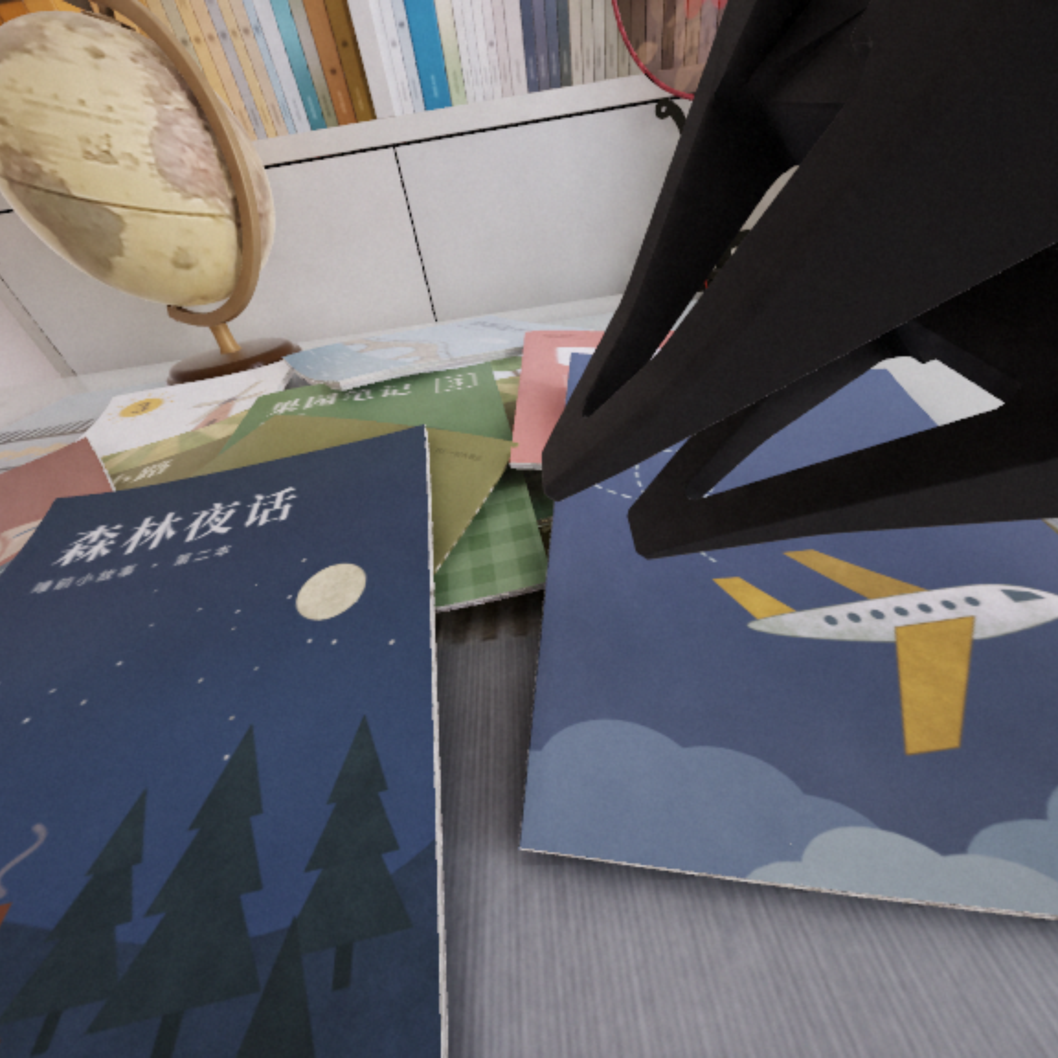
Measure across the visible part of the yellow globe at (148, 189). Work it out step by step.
True size: about 18.3 cm
Opposite edges: (60, 255), (240, 122)
Size in the image = sqrt((240 - 60)^2 + (255 - 122)^2) = 224 px
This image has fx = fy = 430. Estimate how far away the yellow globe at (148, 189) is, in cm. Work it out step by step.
Distance = focal length * true size / size in the image = 430 * 18.3 / 224 = 35.1 cm
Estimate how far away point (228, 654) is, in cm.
13.1
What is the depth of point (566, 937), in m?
0.09
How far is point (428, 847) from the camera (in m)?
0.09
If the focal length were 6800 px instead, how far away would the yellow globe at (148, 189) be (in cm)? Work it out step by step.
Distance = focal length * true size / size in the image = 6800 * 18.3 / 224 = 555.5 cm
